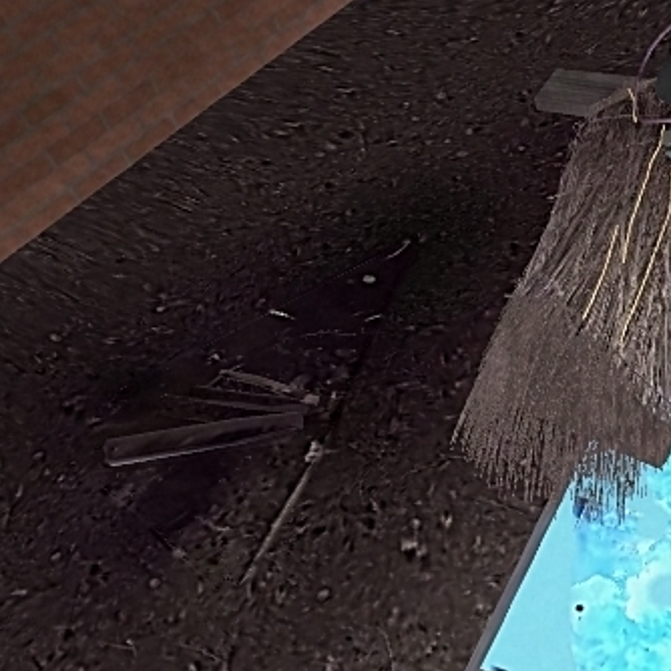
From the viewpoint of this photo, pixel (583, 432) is 1.4 m away.
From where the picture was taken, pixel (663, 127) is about 1.9 m away.
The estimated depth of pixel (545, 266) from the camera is 1.7 m.
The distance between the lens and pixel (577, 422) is 1.5 m.
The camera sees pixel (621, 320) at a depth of 1.6 m.
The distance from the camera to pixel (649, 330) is 1.5 m.
